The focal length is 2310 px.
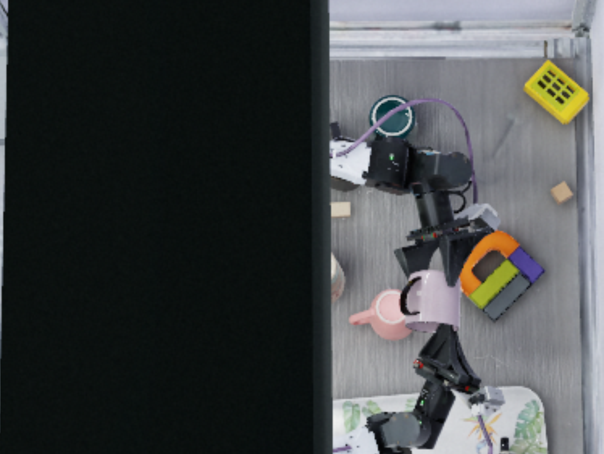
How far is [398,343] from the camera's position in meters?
4.06

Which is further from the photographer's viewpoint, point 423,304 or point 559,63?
point 559,63

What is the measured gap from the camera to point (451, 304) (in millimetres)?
3735

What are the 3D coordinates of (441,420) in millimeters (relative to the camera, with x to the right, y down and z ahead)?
(228, 316, 3768)

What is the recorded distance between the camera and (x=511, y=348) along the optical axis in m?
4.05

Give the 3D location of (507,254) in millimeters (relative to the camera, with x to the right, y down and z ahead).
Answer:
(362, 48, 4064)

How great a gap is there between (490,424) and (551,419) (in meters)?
0.11

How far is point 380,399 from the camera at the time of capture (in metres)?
4.03

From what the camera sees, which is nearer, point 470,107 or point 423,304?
point 423,304

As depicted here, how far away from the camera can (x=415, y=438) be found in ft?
12.10

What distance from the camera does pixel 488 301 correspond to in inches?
159.49

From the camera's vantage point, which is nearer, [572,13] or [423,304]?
[423,304]

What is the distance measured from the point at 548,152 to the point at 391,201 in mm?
293

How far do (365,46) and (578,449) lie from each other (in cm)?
82.4

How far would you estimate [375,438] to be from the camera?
148.29 inches

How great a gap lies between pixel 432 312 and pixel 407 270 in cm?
11.3

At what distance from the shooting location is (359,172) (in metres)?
3.73

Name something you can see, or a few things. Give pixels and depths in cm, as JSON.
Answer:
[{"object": "yellow toy brick", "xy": [559, 112], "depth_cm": 410.2}, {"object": "green rectangular block", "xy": [483, 290], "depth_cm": 405.1}, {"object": "purple rectangular block", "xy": [524, 265], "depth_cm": 405.6}, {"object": "pale pink mug", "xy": [432, 309], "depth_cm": 372.3}]
